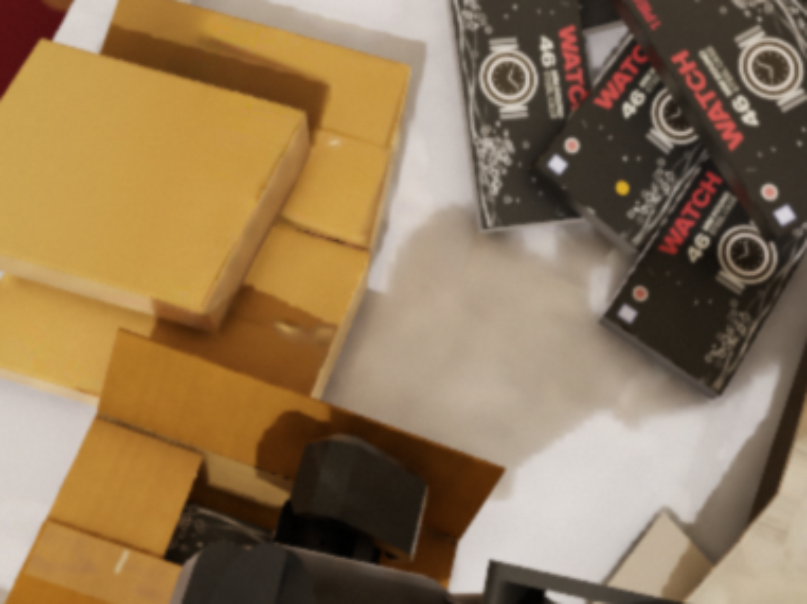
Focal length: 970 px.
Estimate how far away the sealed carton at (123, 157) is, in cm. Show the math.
True span: about 12.3 cm
Edge pixels: (84, 294), (150, 68)
Apparent span = sqrt((150 - 84)^2 + (294 - 68)^2) = 235 px
Distance = focal length * true span / apparent span = 970 * 12.3 / 235 = 50.8 cm
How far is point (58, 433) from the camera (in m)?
0.561
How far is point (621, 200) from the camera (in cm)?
59.4
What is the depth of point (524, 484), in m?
0.567
